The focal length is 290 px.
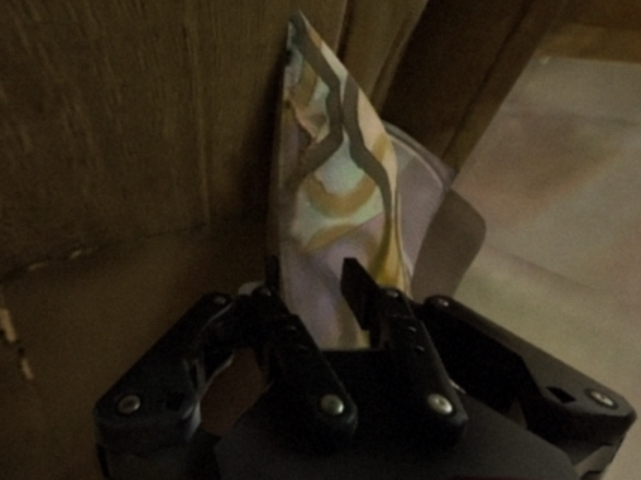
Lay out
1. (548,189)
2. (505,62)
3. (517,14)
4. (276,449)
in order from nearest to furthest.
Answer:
(276,449), (517,14), (505,62), (548,189)

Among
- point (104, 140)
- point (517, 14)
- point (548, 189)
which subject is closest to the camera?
point (104, 140)

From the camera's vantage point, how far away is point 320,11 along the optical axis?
25.2 centimetres

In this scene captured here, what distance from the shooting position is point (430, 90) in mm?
877

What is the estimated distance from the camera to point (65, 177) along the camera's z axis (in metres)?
0.12

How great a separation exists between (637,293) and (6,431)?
78.70 inches

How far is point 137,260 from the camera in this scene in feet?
0.63

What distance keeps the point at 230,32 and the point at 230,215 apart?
16.1cm

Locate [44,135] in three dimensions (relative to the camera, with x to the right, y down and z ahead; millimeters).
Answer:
(-116, -43, 99)

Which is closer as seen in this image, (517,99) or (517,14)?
(517,14)

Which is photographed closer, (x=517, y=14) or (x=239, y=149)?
(x=239, y=149)

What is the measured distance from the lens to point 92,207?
0.14m

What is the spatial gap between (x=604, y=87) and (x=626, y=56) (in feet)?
0.63

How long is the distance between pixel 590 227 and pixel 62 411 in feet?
5.72

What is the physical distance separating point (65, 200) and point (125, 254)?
0.06 meters

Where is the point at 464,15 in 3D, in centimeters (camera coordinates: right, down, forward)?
(32.8, -55.0, 74.8)

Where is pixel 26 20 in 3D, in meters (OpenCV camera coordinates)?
(-0.105, -0.078, 0.080)

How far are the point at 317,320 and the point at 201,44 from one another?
21.4cm

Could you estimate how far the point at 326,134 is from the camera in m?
0.26

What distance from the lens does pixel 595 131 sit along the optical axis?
3.881 ft

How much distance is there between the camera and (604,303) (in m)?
1.52

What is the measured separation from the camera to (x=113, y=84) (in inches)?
4.55

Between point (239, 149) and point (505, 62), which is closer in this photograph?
point (239, 149)
